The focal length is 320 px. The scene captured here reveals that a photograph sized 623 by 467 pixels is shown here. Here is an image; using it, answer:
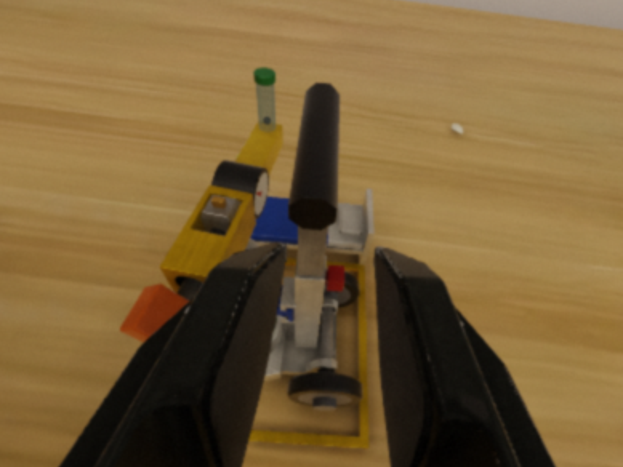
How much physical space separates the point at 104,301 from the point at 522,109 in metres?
0.597

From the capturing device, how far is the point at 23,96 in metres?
0.443

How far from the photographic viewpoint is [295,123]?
433 mm

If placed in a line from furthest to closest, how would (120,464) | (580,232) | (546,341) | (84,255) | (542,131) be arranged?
(542,131), (580,232), (84,255), (546,341), (120,464)

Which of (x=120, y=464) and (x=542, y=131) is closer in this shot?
(x=120, y=464)

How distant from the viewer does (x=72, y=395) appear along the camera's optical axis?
0.227m

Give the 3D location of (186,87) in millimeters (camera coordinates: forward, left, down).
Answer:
(478, 179, -213)

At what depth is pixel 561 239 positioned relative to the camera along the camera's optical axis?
32.5cm

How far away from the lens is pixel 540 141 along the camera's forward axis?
43.4 cm

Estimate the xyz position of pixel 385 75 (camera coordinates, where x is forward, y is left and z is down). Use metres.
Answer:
(0.532, -0.125, -0.265)

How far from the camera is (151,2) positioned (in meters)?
0.676

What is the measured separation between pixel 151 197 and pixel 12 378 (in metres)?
0.177

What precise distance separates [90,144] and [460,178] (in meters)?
0.435

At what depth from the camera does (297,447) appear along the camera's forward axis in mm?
210

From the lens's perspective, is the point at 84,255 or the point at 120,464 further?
the point at 84,255

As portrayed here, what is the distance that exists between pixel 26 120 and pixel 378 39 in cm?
57.8

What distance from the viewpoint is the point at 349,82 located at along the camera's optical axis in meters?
0.512
